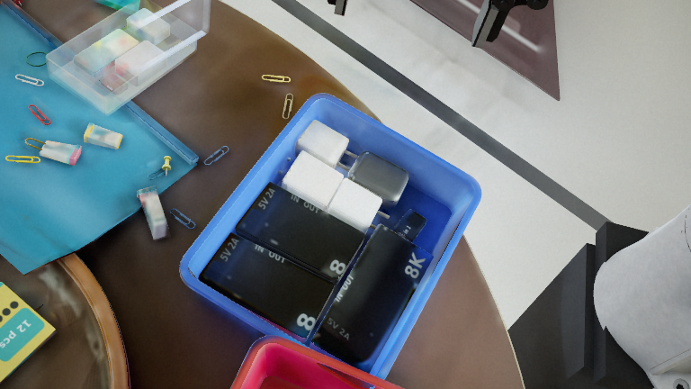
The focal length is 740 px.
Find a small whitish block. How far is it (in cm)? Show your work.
Pixel: (94, 133)
Edge pixels: (85, 131), (119, 144)
Size in the image = √((119 - 85)² + (144 - 131)²) = 36 px
Real size ≈ 3.5 cm
Distance from the camera = focal length · real size / size in the image = 740 · 3.5 / 36 = 71.9 cm
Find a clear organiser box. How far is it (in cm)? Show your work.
Pixel: (166, 33)
Edge pixels: (68, 90), (210, 2)
Size in the image = √((210 - 68)² + (90 - 2)²) = 167 px
Real size ≈ 17.3 cm
Distance from the camera = focal length · real size / size in the image = 740 · 17.3 / 167 = 76.7 cm
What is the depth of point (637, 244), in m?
0.715
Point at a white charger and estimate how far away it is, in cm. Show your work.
Pixel: (361, 206)
Edge pixels: (350, 225), (370, 191)
Size in the image = √((370 - 350)² + (225 - 191)²) = 39 px
Real size ≈ 4.1 cm
Distance from the camera = focal length · real size / size in the image = 740 · 4.1 / 39 = 77.8 cm
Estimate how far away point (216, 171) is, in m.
0.761
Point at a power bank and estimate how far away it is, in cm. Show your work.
Pixel: (371, 308)
Edge pixels: (343, 284), (400, 317)
Size in the image = √((400 - 343)² + (317 - 284)²) = 66 px
Real size ≈ 6.1 cm
Distance from the camera = focal length · real size / size in the image = 740 · 6.1 / 66 = 68.4 cm
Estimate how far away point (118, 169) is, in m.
0.738
